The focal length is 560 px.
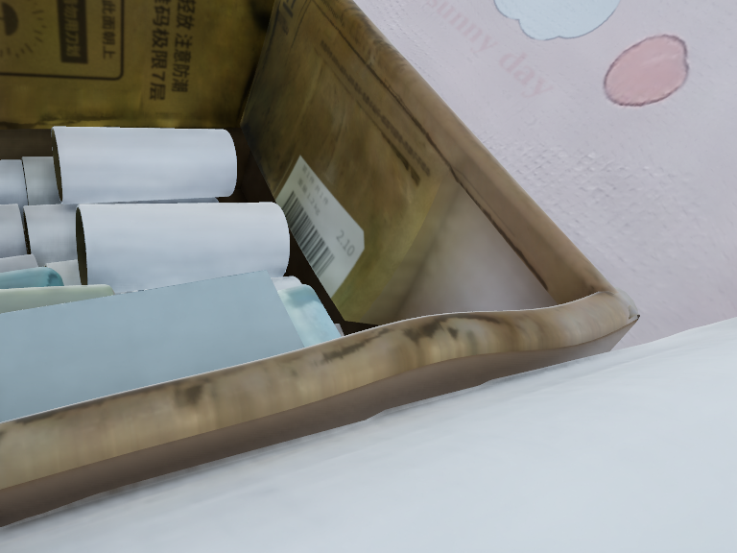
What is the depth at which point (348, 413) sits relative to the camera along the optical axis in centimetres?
13.8

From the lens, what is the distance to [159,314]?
19.2 cm

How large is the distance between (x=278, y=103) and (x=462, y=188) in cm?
16.0

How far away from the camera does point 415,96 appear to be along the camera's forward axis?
256 mm

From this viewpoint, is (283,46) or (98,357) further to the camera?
(283,46)

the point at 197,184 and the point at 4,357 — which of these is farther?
the point at 197,184

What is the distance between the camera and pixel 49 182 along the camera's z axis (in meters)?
0.34

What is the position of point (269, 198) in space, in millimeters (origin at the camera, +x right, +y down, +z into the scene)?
(-75, -59, 424)

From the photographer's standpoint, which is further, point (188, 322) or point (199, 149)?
point (199, 149)

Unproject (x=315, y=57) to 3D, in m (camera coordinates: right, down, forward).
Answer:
(-0.030, -0.124, 0.316)

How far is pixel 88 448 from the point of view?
9.6 cm

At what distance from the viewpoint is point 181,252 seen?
0.28 metres

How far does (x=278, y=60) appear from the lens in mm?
350

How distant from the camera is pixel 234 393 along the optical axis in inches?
4.41

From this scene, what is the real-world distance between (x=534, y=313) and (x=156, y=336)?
12.1 centimetres

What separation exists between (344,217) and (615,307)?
0.16m

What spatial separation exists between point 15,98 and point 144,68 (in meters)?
0.07
